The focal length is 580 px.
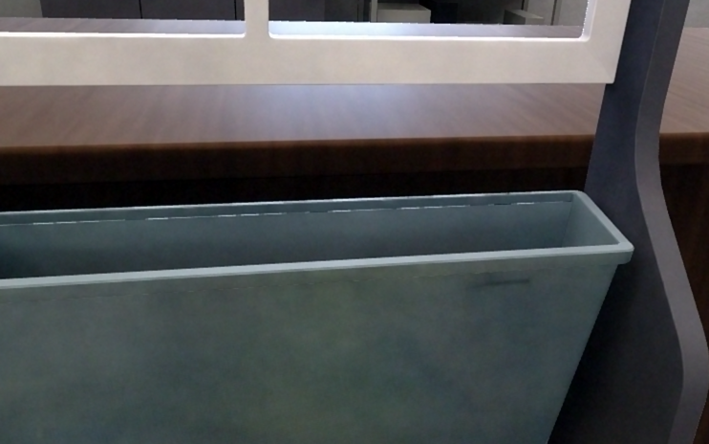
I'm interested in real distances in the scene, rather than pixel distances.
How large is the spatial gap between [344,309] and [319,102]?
250 millimetres

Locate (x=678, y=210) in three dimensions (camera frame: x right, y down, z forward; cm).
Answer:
(25.1, -0.9, 44.2)

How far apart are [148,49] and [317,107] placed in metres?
0.229

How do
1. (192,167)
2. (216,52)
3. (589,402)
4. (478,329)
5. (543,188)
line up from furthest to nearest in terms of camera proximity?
1. (543,188)
2. (192,167)
3. (589,402)
4. (478,329)
5. (216,52)

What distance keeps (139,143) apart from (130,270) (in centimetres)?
13.8

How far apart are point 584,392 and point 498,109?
22.8 centimetres

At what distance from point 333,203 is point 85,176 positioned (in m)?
0.189

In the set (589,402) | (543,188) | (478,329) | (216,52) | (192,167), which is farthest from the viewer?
(543,188)

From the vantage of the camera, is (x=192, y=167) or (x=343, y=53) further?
(x=192, y=167)

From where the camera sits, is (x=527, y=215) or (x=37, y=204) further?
(x=37, y=204)

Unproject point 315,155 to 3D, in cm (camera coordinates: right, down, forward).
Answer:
(-2.4, -4.2, 35.9)

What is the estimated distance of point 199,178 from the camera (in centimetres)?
35.5

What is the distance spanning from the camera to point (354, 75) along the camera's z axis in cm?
20.9

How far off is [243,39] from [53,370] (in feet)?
0.426

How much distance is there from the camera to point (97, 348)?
8.02 inches

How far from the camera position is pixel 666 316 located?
0.208 metres

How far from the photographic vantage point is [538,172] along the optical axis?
1.335 ft

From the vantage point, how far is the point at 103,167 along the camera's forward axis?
0.343 metres

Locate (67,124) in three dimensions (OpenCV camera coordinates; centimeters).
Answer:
(-18.1, -6.2, 36.8)

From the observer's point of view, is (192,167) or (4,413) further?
(192,167)

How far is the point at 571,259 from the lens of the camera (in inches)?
8.29

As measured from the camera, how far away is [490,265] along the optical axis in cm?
20.6

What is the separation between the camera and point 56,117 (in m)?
0.381
